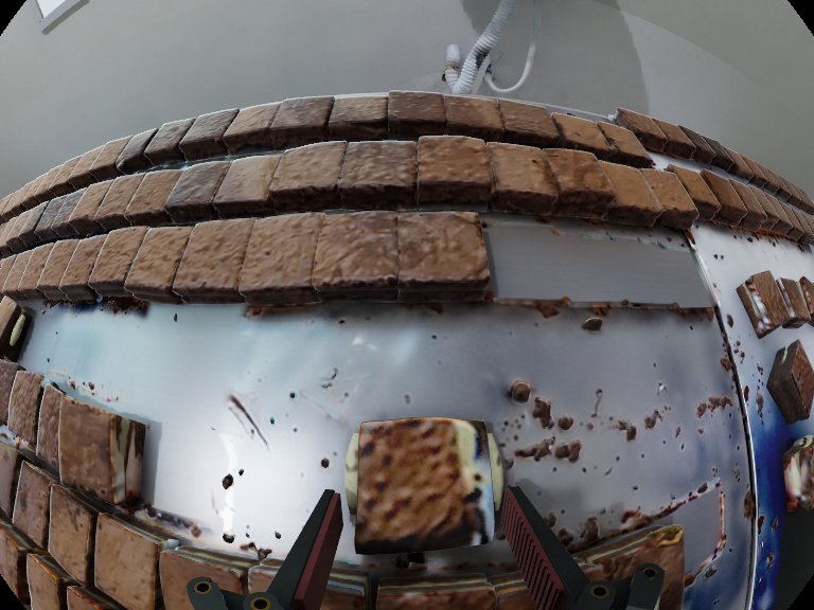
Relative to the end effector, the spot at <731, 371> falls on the right.
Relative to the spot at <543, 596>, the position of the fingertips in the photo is higher.
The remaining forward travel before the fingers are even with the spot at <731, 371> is 1.6 inches.
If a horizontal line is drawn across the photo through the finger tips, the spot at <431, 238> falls above it.
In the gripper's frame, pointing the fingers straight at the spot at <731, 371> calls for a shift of 10.7 inches to the right and 1.6 inches up.
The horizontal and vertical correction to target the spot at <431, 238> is 0.3 inches to the right and 5.5 inches up.
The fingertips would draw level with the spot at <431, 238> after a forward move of 2.4 inches.
